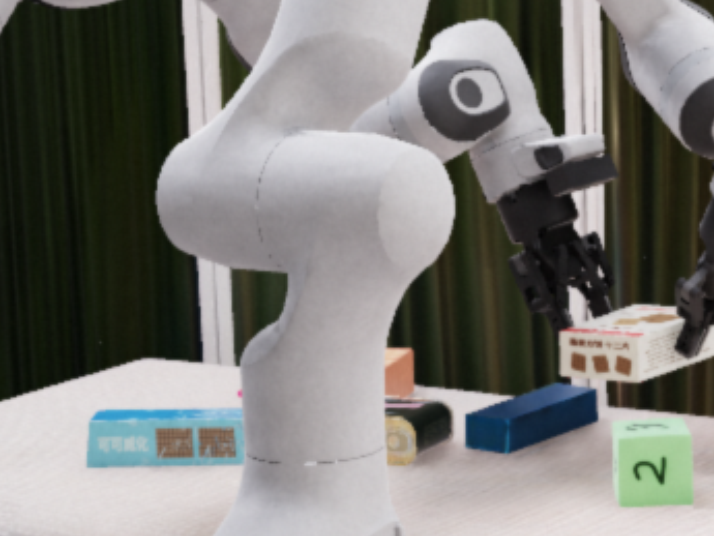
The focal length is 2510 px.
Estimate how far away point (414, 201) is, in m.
1.840
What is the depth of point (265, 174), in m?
1.883
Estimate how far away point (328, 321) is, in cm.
188.0
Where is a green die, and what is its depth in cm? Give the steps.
Location: (646, 474)
Edges: (613, 462), (692, 462)
Apparent size = 692 − 613 = 79 px
Physical size ≈ 7.4 cm
Distance from the camera = focal length × physical size / apparent size = 2510 × 7.4 / 79 = 235.1 cm
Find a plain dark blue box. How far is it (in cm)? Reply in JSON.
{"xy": [516, 429], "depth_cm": 255.1}
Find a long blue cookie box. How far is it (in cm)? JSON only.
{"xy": [168, 429], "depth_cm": 253.4}
